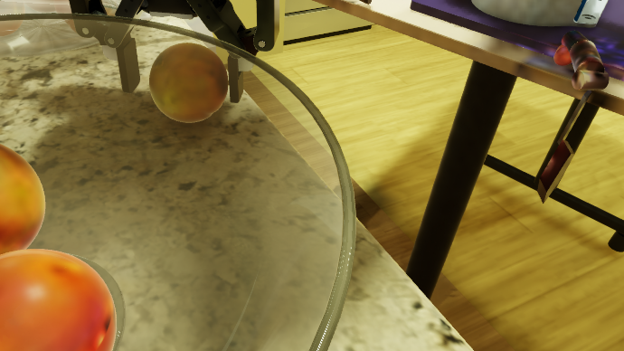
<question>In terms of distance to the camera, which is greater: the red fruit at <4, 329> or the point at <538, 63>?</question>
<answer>the point at <538, 63></answer>
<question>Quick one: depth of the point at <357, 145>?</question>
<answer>1.95 m</answer>
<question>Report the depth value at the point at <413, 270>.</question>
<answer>1.07 m</answer>
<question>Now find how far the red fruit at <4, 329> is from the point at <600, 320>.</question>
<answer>1.57 m</answer>
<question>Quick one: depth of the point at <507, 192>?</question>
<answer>1.80 m</answer>
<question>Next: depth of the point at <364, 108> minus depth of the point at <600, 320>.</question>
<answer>0.77 m</answer>
